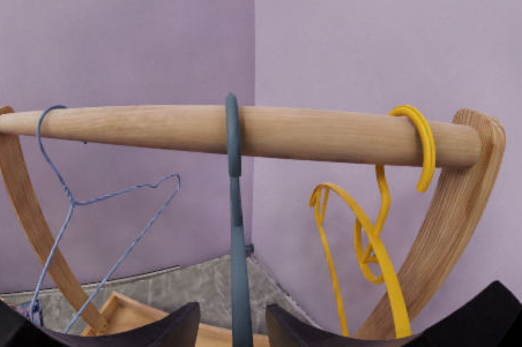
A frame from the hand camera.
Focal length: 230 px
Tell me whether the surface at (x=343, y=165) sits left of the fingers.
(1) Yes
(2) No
2
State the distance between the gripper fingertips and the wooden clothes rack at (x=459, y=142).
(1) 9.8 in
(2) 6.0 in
2
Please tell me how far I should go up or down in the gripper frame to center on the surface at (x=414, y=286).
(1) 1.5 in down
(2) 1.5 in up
1
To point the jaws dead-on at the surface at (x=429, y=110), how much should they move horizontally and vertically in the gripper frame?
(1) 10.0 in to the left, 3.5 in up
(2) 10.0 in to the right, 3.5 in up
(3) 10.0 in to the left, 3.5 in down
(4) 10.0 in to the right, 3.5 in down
2
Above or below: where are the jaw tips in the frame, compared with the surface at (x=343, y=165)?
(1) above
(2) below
2
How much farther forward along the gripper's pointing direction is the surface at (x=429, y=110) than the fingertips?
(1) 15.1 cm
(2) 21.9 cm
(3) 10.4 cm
1
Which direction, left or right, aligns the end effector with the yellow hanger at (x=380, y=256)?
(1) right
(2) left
1
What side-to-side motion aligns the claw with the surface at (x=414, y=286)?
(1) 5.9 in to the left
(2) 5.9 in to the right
2
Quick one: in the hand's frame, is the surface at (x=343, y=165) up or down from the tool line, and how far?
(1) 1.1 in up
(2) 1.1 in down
2
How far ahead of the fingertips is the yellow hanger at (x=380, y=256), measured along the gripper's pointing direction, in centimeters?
1.4 cm
